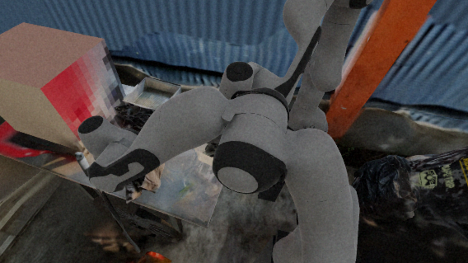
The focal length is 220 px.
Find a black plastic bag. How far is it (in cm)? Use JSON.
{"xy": [381, 185], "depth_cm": 94.6}
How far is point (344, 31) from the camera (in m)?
0.782
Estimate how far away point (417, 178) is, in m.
0.895
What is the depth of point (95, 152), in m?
0.624
